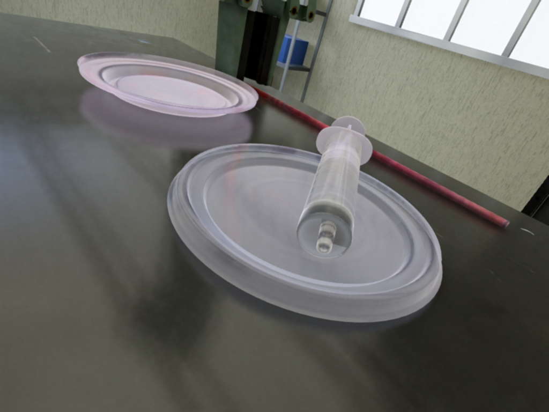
- What's the depth of the pinkish translucent lid at (212, 100) in this frame?
A: 8.2 inches
B: 5.1 inches
C: 13.4 inches
- A
- Can you see whether the clear plastic syringe at (348, 144) or the thin red stick at (451, 196) is farther from the camera?
A: the thin red stick
B: the clear plastic syringe
- A
- Quick one: depth of pixel (73, 180)?
A: 6.3 inches
B: 13.8 inches
C: 9.3 inches
D: 4.3 inches
- D
- Need to know how much deeper pixel (233, 57) is than pixel (299, 396).
A: 2.1 inches
B: 12.4 inches
C: 3.8 inches
D: 6.9 inches
- D
- Where along the depth axis is pixel (79, 262), counting from the camera?
A: 0.4 inches
B: 0.9 inches
C: 1.6 inches
D: 3.2 inches
- D
- How far away does pixel (388, 176) sit from the point where this was shot?
A: 13.5 inches
B: 7.1 inches
- B
